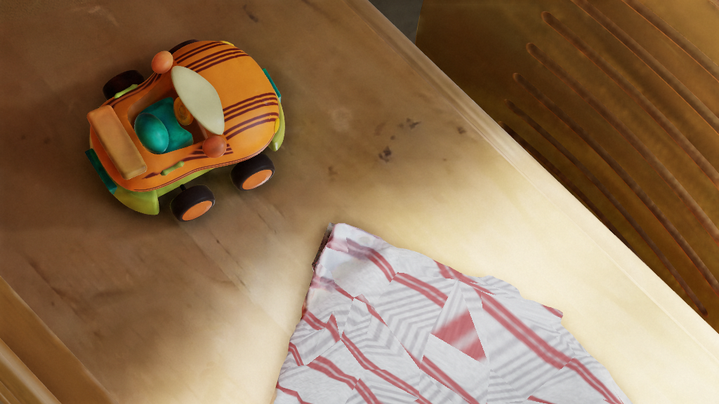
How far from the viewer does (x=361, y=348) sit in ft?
3.89

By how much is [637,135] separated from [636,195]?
0.186 feet

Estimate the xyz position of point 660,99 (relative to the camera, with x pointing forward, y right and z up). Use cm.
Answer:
(130.5, 19.9, 6.7)

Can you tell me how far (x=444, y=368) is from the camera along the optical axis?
1.18 m

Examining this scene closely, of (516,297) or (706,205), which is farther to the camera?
(706,205)

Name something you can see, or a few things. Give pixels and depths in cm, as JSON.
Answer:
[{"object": "orange toy car", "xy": [192, 125], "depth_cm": 121.5}]

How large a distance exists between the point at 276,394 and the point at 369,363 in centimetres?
5.9

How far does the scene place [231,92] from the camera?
3.906 ft

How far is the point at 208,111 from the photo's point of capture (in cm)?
117.9

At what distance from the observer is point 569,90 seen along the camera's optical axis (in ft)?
4.50

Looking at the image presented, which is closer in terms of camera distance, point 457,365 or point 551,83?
point 457,365

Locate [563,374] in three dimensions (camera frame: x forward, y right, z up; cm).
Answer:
(118.4, 12.2, -10.3)

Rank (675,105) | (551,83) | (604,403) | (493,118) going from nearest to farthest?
(604,403)
(675,105)
(551,83)
(493,118)

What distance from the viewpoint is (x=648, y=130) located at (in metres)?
1.33

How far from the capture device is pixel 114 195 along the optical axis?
122.0 centimetres

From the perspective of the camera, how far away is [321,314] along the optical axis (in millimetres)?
1194

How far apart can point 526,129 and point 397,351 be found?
12.51 inches

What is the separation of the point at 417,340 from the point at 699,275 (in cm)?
27.2
